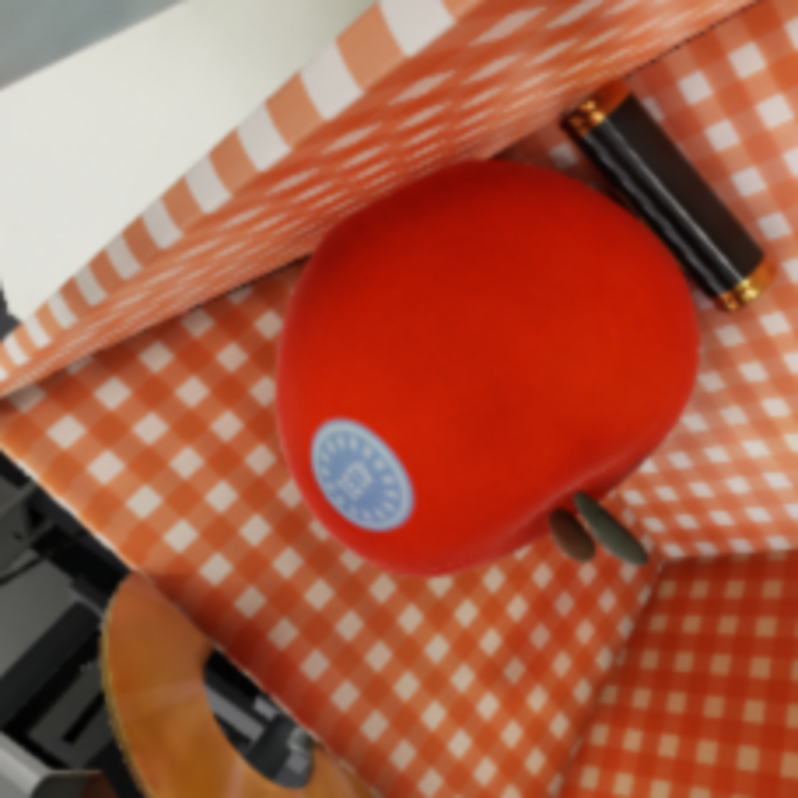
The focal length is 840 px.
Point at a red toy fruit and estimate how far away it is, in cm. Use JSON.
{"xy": [463, 393], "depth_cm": 12.6}
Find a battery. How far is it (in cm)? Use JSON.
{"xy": [593, 120], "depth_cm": 14.9}
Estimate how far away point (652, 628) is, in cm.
22.7
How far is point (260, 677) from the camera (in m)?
0.177
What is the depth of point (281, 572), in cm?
18.1
